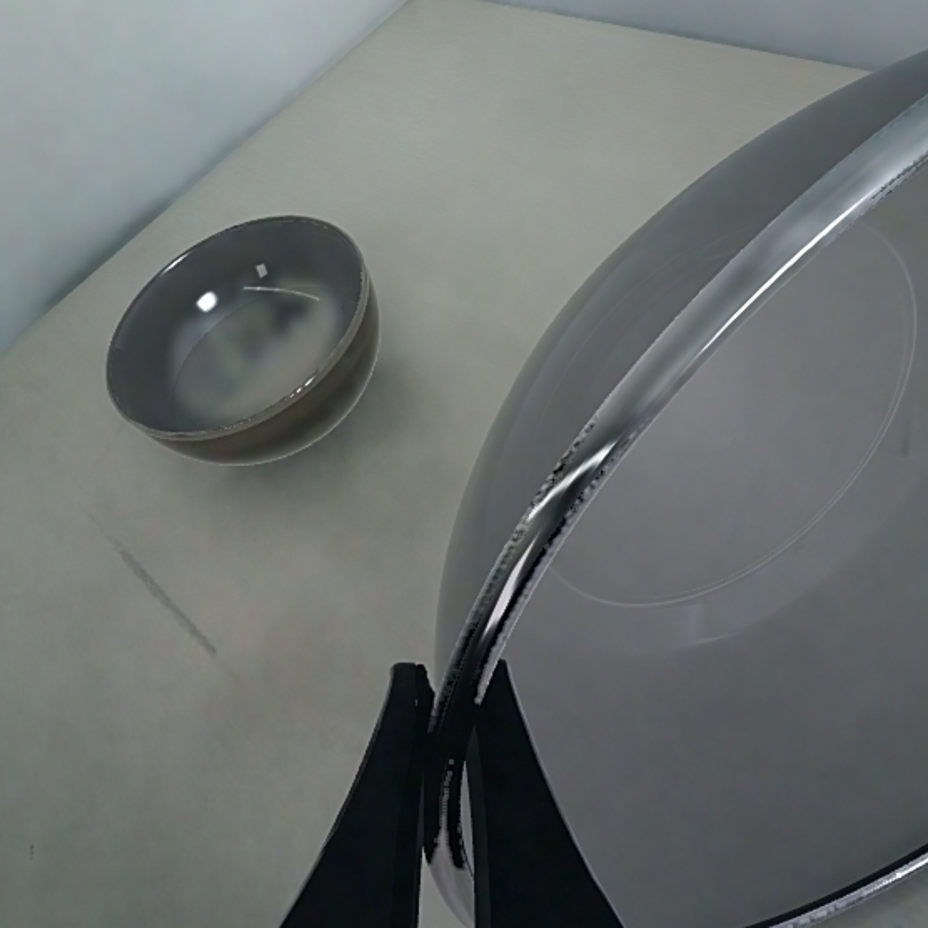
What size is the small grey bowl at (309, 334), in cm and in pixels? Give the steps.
Real size: about 13.4 cm
Edges: (117, 412), (373, 284)
Size in pixels = sqrt((373 - 117)^2 + (412 - 284)^2) = 286 px
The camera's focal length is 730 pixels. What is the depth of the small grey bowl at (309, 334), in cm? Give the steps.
Distance = focal length * real size / size in pixels = 730 * 13.4 / 286 = 34.2 cm
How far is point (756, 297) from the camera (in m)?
0.071
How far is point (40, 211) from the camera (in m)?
0.482
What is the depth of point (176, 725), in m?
0.317
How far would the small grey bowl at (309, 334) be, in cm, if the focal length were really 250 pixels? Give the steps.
Distance = focal length * real size / size in pixels = 250 * 13.4 / 286 = 11.7 cm
